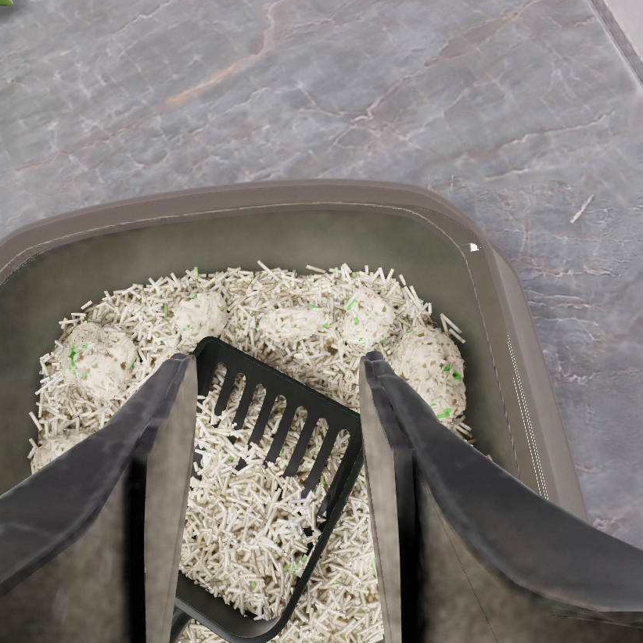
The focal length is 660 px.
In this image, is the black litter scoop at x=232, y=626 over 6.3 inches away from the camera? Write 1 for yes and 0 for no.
1
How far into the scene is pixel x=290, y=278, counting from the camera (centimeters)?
About 35.1 centimeters
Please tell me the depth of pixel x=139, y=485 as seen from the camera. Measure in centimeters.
About 9.2 centimeters
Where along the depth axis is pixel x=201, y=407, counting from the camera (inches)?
About 13.1 inches
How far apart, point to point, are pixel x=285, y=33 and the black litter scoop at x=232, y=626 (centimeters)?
About 37.4 centimeters
